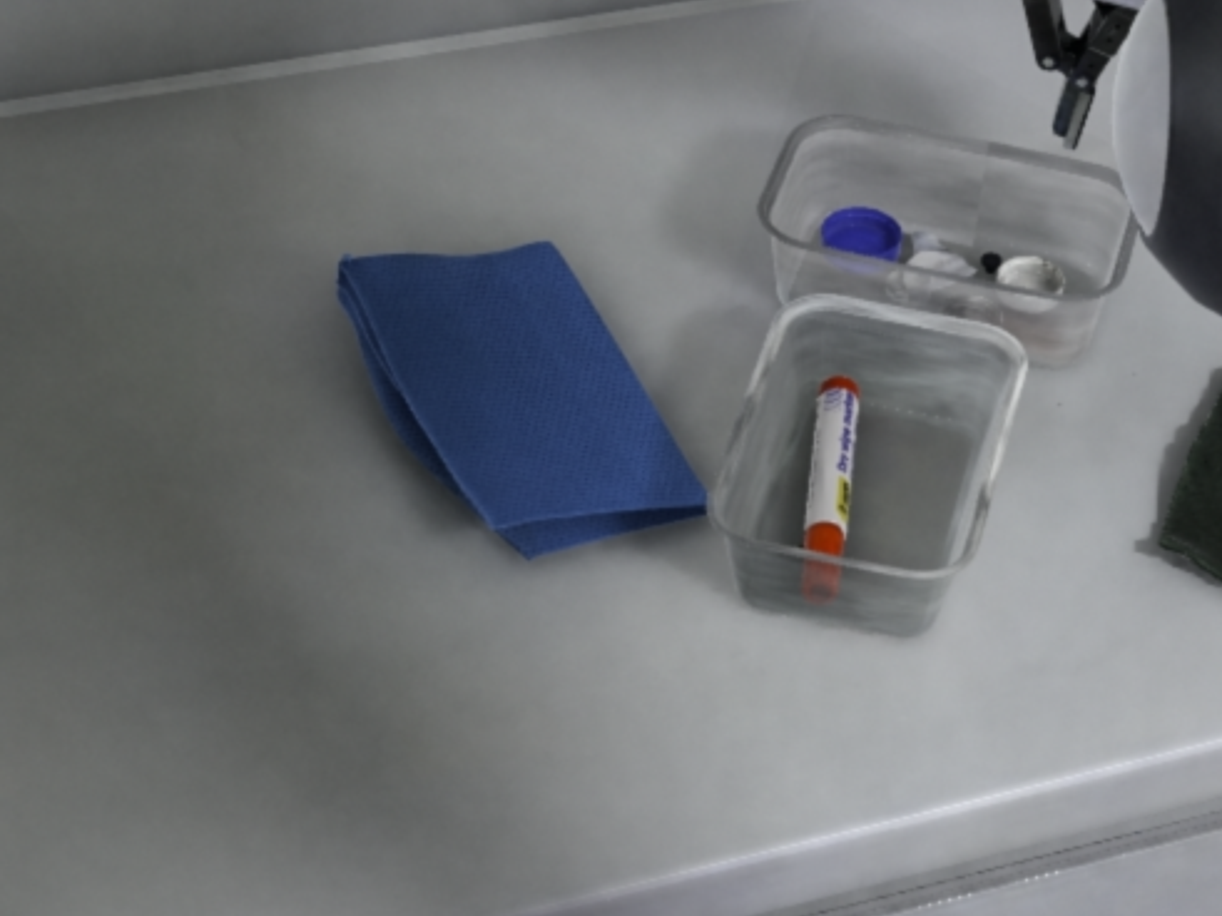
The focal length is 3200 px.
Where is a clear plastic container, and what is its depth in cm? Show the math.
Location: (937, 372)
Opposite edges: (732, 428), (992, 498)
Size in pixels = sqrt((992 - 732)**2 + (498 - 428)**2) = 269 px
True size ~ 11.8 cm
Distance = focal length * true size / size in pixels = 3200 * 11.8 / 269 = 140.4 cm
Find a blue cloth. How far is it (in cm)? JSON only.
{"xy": [518, 426], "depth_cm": 142.0}
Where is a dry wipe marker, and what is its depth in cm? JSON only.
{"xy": [837, 464], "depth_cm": 142.3}
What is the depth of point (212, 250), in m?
1.528
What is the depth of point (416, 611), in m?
1.357
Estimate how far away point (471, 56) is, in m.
1.669
